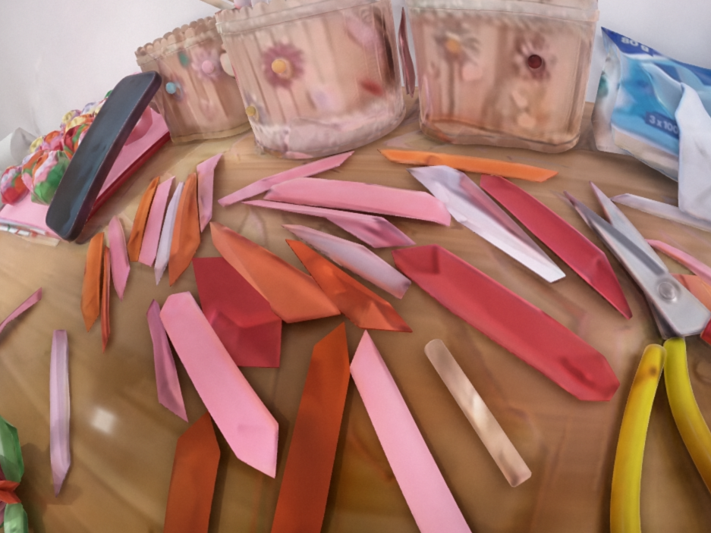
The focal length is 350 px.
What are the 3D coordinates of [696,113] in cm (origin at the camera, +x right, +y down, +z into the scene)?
(20.5, -9.1, 12.5)

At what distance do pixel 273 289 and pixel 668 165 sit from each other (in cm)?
22.2

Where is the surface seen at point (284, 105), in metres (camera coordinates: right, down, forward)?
(-0.042, -0.094, 0.188)

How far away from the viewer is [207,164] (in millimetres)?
226

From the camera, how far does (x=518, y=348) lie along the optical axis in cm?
10.8

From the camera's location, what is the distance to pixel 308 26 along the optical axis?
0.151 m

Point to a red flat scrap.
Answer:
(262, 347)

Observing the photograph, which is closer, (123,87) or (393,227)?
(393,227)

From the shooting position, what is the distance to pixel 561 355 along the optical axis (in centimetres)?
10.2

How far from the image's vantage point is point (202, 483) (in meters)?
0.094

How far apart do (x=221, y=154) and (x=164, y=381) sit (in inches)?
6.94

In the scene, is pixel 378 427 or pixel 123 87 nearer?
pixel 378 427

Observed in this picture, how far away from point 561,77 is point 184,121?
28.5cm

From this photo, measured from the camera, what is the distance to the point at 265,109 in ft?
0.639

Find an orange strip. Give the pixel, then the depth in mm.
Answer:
(328,402), 109 mm

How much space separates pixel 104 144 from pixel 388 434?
274 mm

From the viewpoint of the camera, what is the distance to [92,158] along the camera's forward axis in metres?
0.213

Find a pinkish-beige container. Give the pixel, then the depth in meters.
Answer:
[489, 36], 0.144 meters

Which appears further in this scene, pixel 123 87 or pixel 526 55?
pixel 123 87

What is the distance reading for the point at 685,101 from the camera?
128 millimetres

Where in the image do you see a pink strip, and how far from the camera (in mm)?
(414, 458), 92 mm
